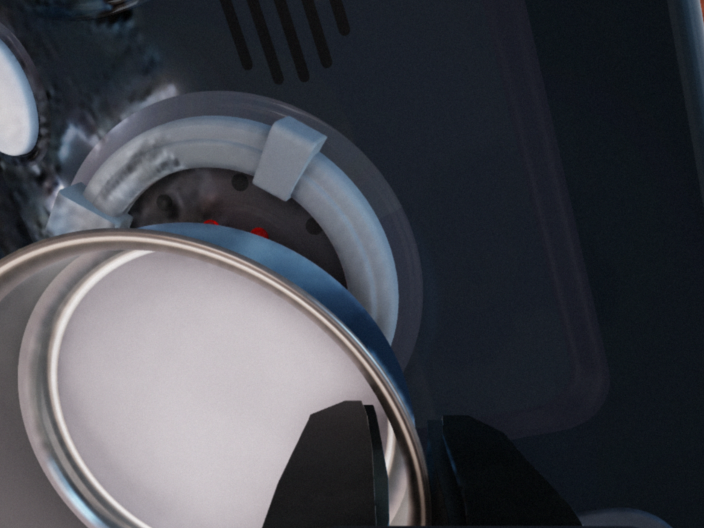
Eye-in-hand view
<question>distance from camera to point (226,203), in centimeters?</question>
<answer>14.6cm</answer>
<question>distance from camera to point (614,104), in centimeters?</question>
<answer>12.6cm</answer>
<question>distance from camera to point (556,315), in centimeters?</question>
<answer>14.3cm</answer>
